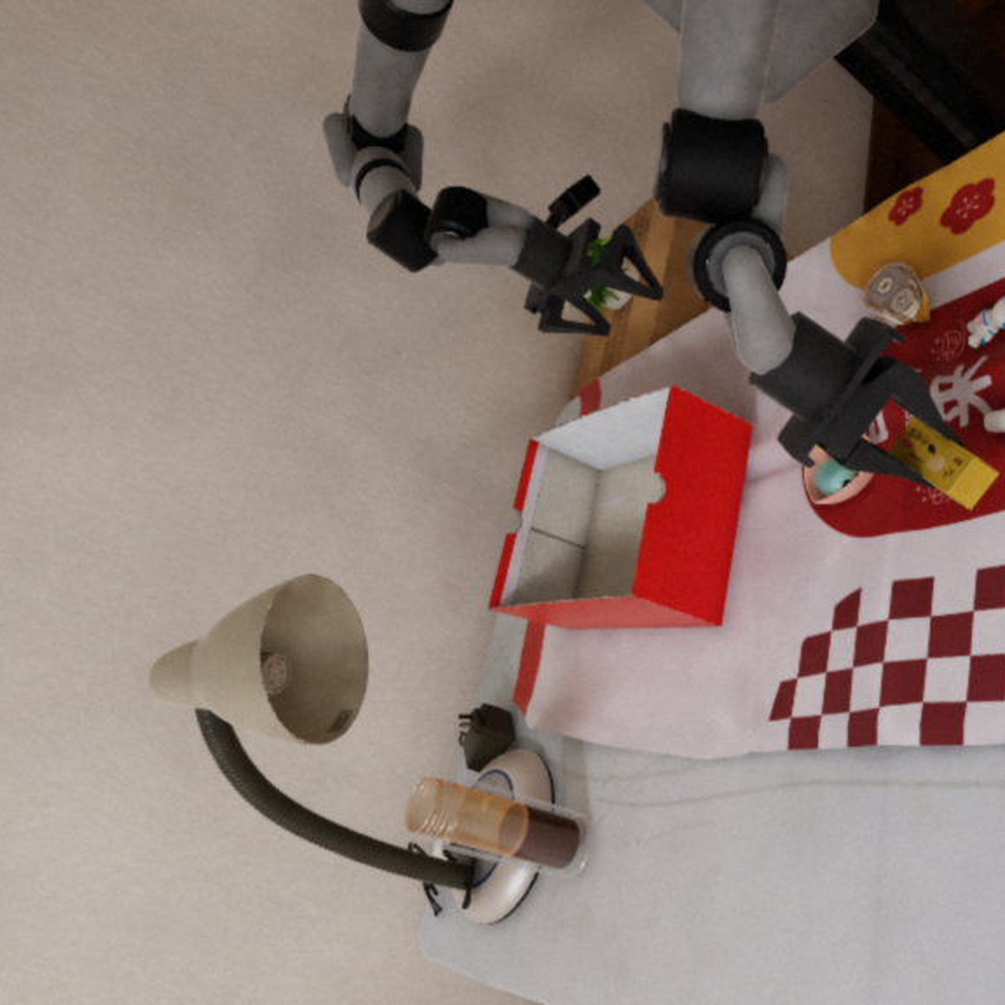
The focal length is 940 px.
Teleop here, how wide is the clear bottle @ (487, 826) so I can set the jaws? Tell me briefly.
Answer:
Somewhere near 59 millimetres.
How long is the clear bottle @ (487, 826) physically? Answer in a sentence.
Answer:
That's around 172 millimetres.
